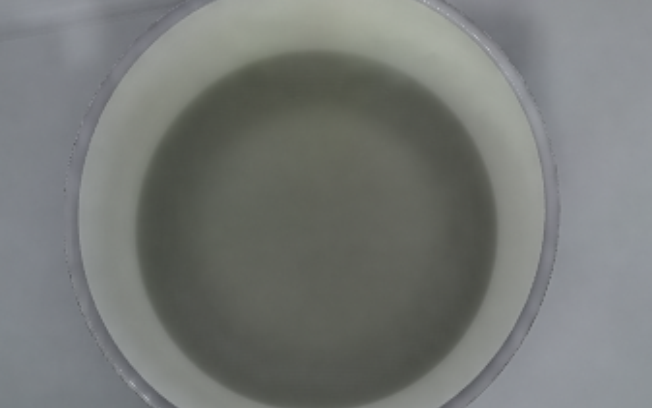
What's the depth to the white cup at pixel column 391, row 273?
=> It's about 24.4 cm away.
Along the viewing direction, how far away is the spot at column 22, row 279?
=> That's 24.9 cm.
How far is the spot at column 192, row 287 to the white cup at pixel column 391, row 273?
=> The distance is about 4.9 cm.
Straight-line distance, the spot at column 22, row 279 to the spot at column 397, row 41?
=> That's roughly 11.5 cm.
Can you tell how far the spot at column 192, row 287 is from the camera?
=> I'd say 24.3 cm.
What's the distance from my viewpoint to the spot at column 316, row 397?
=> About 23.6 cm.
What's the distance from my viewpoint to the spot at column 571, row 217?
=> Somewhere near 25.0 cm.
